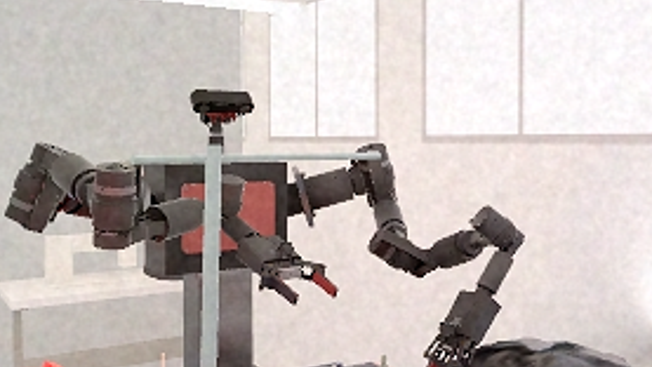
Distance from the surface at 276,264 to the surface at 213,281? Roughly is fine. Don't use digits. Forty-eight centimetres
Is the separation between the surface at 276,215 and the camera under 100 centimetres? (yes/no) No
Distance of the surface at 462,344 from the lens? Roughly is fine. Don't use digits. One hundred forty-five centimetres
Camera distance of the surface at 213,281? Roughly is fine. Don't use digits. One hundred five centimetres
Where along the depth axis is the surface at 276,264, counting from the camera? Roughly is fine. Don't use digits. One hundred fifty-two centimetres
